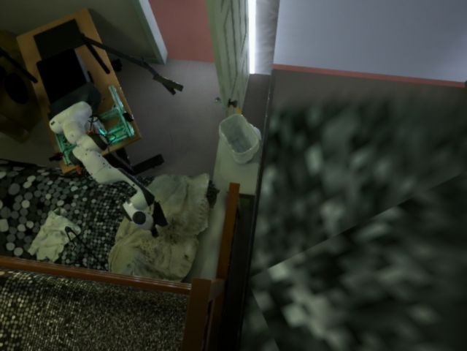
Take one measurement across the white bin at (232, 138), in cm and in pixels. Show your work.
Real size ≈ 19.9 cm
Opposite edges: (226, 146), (253, 129)
Apparent size = √((253 − 226)² + (146 − 129)²) = 32 px
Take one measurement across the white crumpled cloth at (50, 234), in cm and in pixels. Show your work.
Real size ≈ 19.4 cm
Opposite edges: (41, 227), (64, 246)
Apparent size = √((64 − 41)² + (246 − 227)²) = 30 px
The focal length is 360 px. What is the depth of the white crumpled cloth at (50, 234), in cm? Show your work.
Distance from the camera = focal length × real size / apparent size = 360 × 19.4 / 30 = 232.8 cm
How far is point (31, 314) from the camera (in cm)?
135.1
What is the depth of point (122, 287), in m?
1.421
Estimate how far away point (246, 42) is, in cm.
283.6
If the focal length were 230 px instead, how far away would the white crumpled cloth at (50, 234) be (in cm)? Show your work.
Distance from the camera = focal length × real size / apparent size = 230 × 19.4 / 30 = 148.7 cm
